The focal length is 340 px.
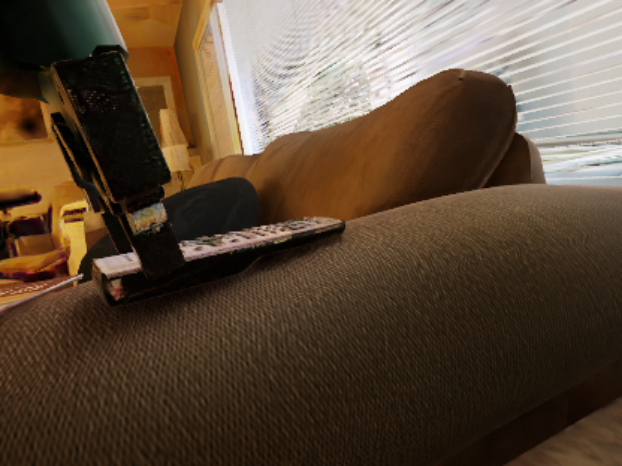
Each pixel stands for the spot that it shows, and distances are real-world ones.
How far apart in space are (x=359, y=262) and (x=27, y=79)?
0.228m

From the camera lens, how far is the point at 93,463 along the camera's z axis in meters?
0.137

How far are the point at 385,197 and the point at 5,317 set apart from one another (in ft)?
1.288

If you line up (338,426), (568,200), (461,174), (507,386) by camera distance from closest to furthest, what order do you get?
1. (338,426)
2. (507,386)
3. (568,200)
4. (461,174)

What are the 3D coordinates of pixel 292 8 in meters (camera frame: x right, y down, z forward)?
(-0.092, -0.923, 1.334)

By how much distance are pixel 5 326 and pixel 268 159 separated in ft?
2.188

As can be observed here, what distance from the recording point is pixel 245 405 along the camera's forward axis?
0.555ft

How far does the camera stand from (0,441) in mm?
132

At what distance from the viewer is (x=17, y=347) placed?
0.167 meters

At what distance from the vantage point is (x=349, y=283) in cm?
23.2

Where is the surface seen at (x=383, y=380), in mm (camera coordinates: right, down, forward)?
(38, 85, 210)

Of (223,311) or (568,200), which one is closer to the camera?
(223,311)

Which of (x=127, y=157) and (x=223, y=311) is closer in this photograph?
(x=127, y=157)

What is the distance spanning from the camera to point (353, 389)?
199mm

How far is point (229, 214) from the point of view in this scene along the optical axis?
56.7 cm

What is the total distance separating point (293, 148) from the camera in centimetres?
70.4

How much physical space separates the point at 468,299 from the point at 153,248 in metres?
0.210
